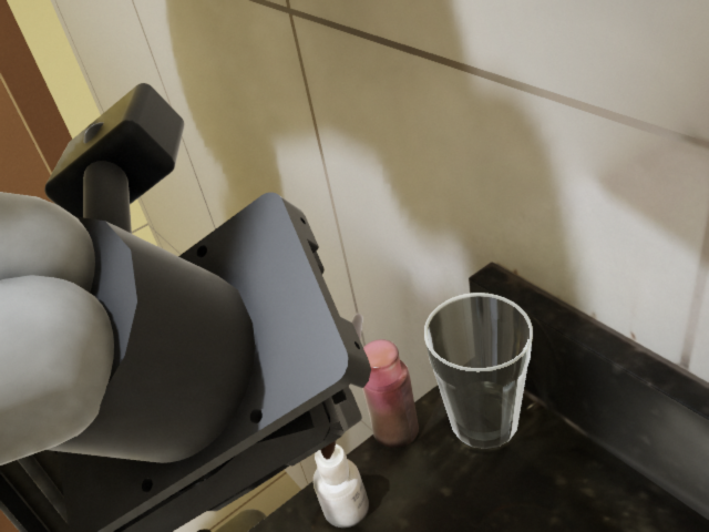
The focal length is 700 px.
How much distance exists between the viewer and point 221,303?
0.189m

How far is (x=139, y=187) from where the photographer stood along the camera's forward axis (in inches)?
9.31

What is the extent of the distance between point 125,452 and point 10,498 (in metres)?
0.669

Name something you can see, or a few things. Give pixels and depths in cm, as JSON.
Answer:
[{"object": "white dropper bottle", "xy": [355, 503], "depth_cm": 44.1}, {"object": "pink capped bottle", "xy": [386, 408], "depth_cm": 46.3}, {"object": "clear drinking glass", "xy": [461, 327], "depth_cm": 47.5}]

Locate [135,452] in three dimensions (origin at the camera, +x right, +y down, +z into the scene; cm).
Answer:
(-5.6, 4.8, 18.0)

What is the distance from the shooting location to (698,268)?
1.171 feet

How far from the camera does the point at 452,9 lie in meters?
0.403

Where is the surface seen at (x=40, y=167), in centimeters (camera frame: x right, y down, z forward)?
(-52.5, -16.4, 117.6)

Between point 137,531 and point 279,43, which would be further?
point 279,43

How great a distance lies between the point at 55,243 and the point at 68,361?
30 millimetres

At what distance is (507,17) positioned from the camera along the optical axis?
1.223 feet

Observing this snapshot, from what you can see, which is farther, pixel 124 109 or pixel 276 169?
pixel 276 169

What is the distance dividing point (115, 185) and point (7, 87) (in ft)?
3.319

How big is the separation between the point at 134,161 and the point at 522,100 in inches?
9.50

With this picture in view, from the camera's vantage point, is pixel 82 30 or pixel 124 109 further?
pixel 82 30

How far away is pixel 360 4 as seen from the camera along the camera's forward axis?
0.470 m

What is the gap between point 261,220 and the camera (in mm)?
209

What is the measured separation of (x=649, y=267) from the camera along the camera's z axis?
1.257 feet
